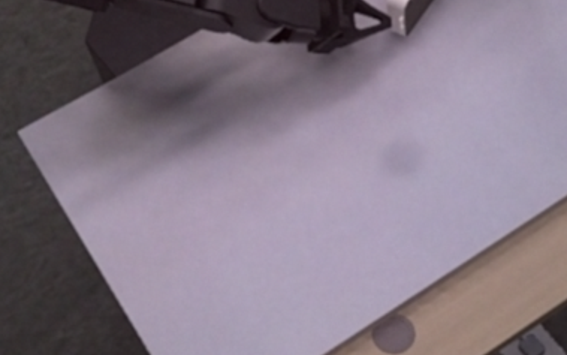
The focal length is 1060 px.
The camera sees point (33, 216) at a depth of 7.2 ft.
Between point (33, 216) and point (243, 69), the distance is 3.1 ft.
In camera coordinates, point (299, 156) has a depth of 4.4 ft.
Point (124, 162) and point (299, 156) sit about 0.8 ft from each other.
